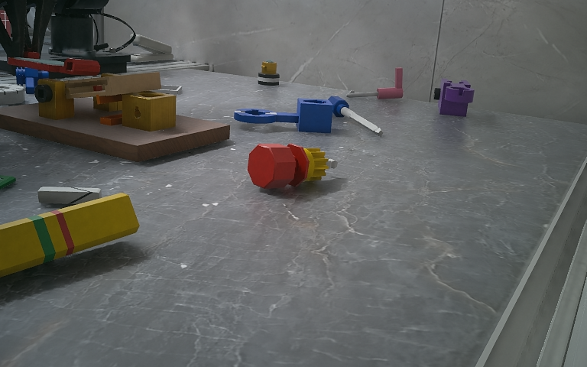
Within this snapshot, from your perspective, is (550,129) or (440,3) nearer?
(550,129)

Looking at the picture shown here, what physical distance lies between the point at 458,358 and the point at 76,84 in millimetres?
480

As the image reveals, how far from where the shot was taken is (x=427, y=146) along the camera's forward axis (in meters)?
0.706

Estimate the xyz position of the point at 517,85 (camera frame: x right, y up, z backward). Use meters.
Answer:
(0.353, 0.155, -1.040)

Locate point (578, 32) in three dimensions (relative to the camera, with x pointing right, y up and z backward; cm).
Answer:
(42.5, 22.5, -98.2)

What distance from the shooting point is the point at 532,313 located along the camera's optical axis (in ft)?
1.196

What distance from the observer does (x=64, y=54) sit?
3.304 ft

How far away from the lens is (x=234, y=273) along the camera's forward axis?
357mm

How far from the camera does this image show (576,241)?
0.510m

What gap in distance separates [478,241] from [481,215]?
5.9 centimetres

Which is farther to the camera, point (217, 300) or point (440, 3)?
point (440, 3)

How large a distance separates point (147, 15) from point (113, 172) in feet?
2.959

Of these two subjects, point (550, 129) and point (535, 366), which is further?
point (550, 129)

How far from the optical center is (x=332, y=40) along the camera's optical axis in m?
1.172

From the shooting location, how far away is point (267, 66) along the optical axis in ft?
3.496

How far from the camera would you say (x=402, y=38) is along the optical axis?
111.1 cm

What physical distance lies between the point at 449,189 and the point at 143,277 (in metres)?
0.294
